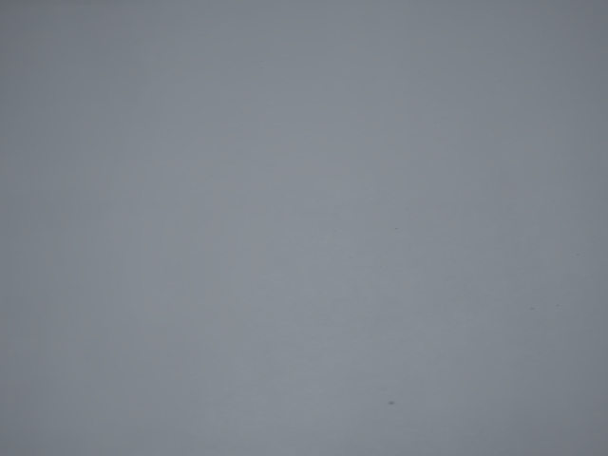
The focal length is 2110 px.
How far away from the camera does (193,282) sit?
81.7 cm

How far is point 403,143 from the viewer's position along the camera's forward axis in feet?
2.989

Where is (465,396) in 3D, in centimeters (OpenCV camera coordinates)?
(5.6, 5.8, 73.1)

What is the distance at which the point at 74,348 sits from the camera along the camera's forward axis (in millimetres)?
780

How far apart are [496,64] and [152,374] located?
291 mm

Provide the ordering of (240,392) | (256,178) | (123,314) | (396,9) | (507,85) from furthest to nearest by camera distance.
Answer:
(396,9)
(507,85)
(256,178)
(123,314)
(240,392)

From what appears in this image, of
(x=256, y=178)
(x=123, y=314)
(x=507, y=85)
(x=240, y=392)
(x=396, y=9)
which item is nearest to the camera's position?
(x=240, y=392)

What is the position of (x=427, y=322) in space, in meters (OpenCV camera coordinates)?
(0.046, 0.035, 0.777)

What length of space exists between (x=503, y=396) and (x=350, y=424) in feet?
0.179

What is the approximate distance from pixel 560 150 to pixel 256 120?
0.140 metres

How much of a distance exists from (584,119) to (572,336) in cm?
18.2

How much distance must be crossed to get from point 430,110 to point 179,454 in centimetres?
27.8

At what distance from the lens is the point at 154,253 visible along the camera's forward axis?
84.0 cm

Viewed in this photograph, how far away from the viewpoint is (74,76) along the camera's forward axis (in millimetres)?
1002

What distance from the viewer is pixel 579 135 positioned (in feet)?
2.970

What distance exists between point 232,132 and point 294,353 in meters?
0.193

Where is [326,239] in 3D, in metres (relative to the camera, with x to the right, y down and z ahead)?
(0.009, 0.005, 0.839)

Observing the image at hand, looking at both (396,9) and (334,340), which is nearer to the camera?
(334,340)

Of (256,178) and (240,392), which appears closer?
(240,392)

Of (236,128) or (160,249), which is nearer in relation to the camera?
(160,249)

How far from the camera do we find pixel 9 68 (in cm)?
101.6

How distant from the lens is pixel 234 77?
98.7 cm

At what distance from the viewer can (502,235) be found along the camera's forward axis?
0.832 m
